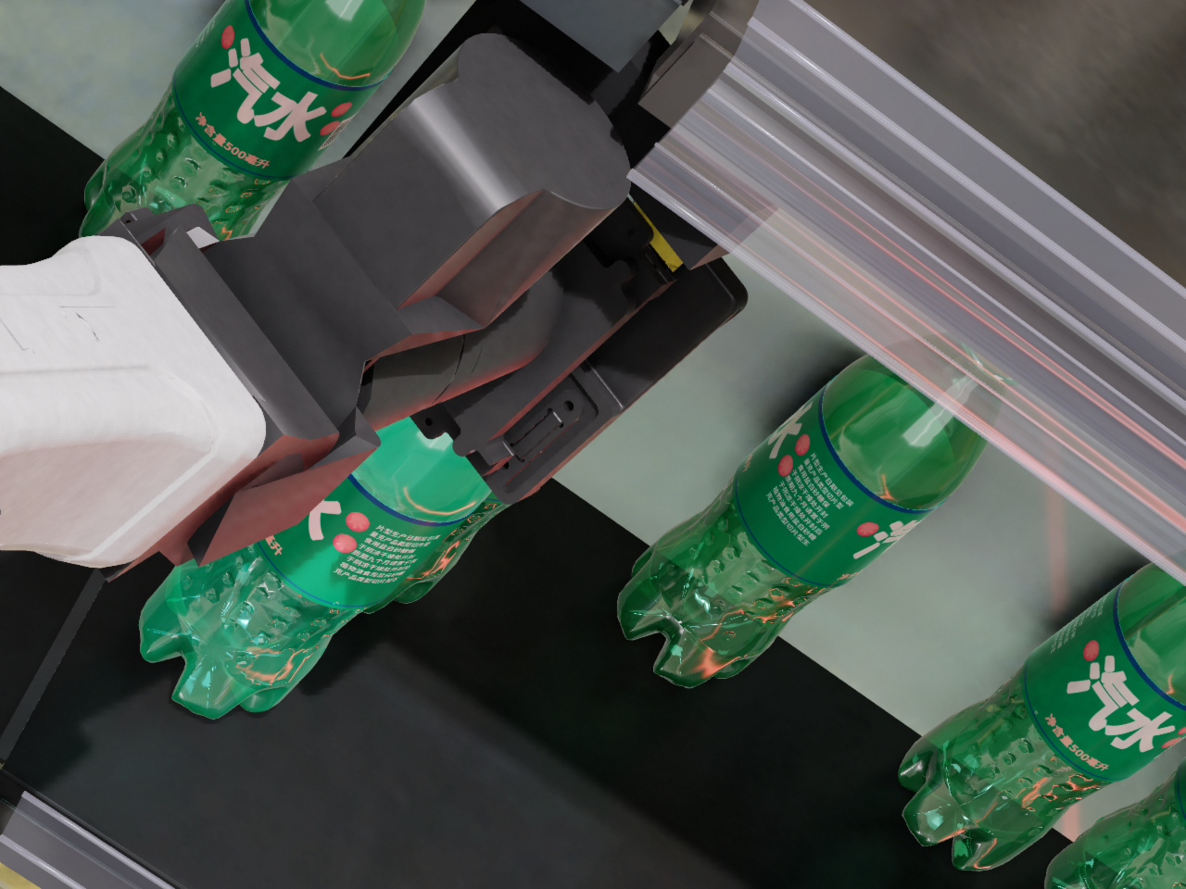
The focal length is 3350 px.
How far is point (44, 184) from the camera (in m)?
1.282
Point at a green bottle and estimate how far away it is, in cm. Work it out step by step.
Location: (805, 470)
Endpoints: (738, 466), (844, 583)
Apparent size = √((844 - 738)² + (583 - 466)²) = 158 px
True size ≈ 6.0 cm
Distance = focal length × true size / apparent size = 3350 × 6.0 / 158 = 127.2 cm
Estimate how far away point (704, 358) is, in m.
1.288
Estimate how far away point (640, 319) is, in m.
0.969
